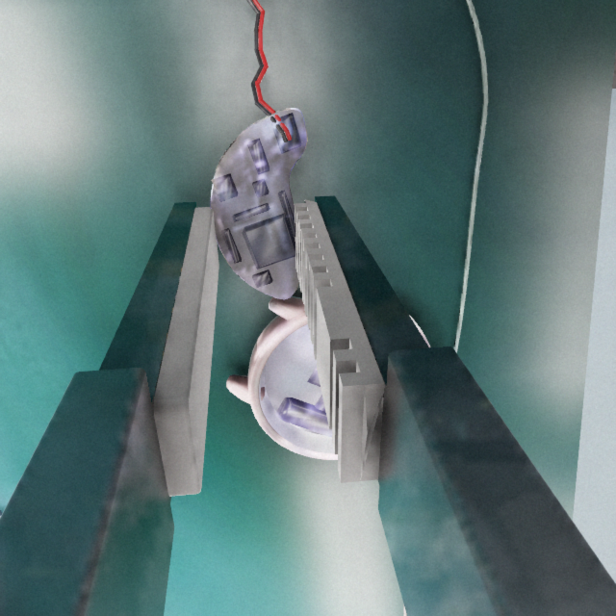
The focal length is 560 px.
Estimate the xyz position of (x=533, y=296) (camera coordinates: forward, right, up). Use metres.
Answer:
(0.132, 0.053, 0.003)

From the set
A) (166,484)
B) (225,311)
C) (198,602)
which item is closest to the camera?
(166,484)

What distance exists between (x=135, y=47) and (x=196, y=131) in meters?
0.017

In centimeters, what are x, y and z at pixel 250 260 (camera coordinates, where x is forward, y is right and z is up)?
(10.0, -1.0, 0.8)

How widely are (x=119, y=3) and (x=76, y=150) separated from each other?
0.027m

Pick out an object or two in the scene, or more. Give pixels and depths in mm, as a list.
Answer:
- circuit board [266, 147]: 91 mm
- thin wire [470, 238]: 121 mm

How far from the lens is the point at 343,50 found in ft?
0.338

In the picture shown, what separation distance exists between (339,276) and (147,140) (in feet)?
0.189

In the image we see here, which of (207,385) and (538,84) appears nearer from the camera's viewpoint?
(207,385)

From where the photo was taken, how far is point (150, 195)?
0.368ft

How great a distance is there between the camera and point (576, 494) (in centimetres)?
128.0

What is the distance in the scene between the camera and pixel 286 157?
0.301 feet

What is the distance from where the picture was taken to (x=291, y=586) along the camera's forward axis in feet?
0.567

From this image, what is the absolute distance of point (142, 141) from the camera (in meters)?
0.107

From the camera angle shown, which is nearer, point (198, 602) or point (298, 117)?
point (298, 117)

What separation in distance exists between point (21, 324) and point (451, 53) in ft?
0.343

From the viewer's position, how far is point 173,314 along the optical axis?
2.48 inches

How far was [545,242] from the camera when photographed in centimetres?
12.6
